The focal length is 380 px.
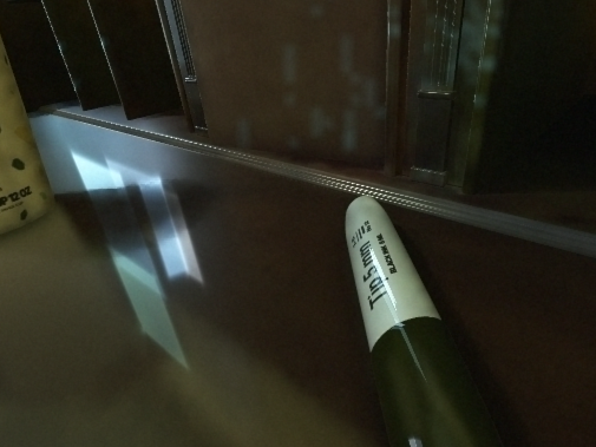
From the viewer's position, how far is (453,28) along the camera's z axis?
0.160 meters

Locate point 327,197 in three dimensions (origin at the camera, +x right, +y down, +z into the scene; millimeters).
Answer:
(16, -14, 204)

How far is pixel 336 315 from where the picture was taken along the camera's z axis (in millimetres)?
123

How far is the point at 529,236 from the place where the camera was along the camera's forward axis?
150 millimetres

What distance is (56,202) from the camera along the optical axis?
0.235m

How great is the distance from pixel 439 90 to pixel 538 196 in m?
0.067

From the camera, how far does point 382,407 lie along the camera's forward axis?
0.081 meters

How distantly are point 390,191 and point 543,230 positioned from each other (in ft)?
0.231

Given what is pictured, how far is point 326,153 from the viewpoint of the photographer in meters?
0.242

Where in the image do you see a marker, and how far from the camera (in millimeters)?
(380, 255), 119 millimeters

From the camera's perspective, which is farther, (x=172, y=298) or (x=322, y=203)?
(x=322, y=203)

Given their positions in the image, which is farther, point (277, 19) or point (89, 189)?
point (89, 189)

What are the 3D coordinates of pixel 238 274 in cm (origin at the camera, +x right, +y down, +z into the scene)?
(-2.3, 2.0, 14.9)

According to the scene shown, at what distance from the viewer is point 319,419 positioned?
0.297ft

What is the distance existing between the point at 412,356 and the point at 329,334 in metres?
0.038

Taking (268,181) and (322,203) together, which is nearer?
(322,203)

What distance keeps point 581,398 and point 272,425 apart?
76 millimetres

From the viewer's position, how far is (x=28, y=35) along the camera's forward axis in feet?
1.734
